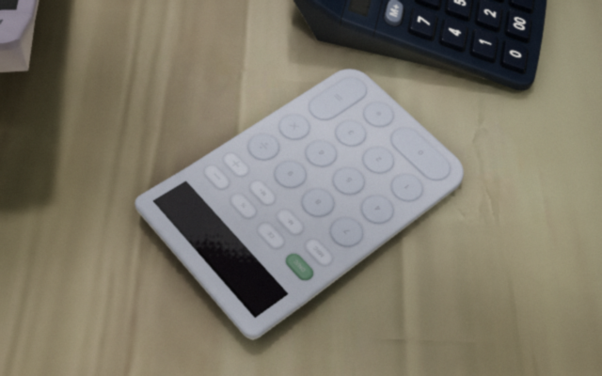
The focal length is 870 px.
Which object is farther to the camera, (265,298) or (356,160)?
(356,160)

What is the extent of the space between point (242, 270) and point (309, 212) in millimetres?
43

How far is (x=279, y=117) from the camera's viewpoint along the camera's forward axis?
1.414ft

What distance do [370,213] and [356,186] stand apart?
1.6 centimetres

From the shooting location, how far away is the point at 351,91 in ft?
1.449

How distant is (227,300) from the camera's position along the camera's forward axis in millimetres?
375

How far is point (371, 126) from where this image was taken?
432 millimetres

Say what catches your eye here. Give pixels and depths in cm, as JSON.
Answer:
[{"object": "white calculator", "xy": [359, 153], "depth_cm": 42.3}]

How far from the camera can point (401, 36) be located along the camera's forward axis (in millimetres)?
442

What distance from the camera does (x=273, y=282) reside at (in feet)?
1.254

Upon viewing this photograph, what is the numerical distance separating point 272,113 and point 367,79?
0.178ft

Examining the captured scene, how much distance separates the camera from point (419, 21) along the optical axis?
0.446 meters

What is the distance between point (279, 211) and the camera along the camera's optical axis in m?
0.401

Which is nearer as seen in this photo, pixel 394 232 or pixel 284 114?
pixel 394 232

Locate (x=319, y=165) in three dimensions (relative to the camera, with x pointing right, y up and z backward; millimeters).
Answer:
(9, 11, -417)

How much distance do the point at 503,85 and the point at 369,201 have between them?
0.103 metres

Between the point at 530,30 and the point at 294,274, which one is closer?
the point at 294,274

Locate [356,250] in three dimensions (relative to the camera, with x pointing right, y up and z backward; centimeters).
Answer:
(2.5, -2.8, -39.4)
